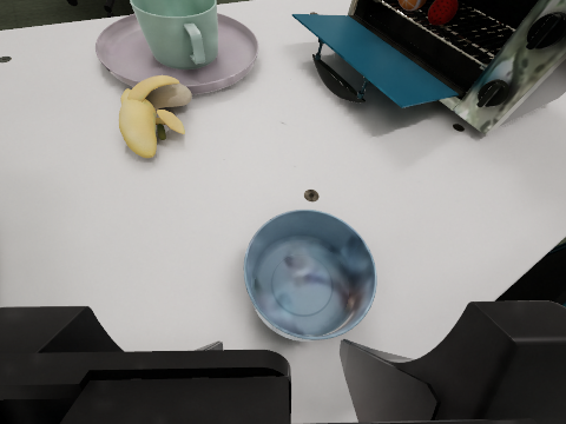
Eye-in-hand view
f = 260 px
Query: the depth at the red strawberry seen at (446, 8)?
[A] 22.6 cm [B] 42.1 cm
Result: [B]
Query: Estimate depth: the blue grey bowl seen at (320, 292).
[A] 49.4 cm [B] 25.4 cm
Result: [B]
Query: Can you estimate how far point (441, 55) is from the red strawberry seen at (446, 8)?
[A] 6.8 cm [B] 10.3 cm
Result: [A]
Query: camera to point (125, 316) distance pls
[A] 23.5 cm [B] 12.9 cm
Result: [A]
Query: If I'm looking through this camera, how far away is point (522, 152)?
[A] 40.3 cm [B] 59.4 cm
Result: [A]
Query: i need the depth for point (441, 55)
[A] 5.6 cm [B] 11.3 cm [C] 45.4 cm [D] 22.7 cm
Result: [C]
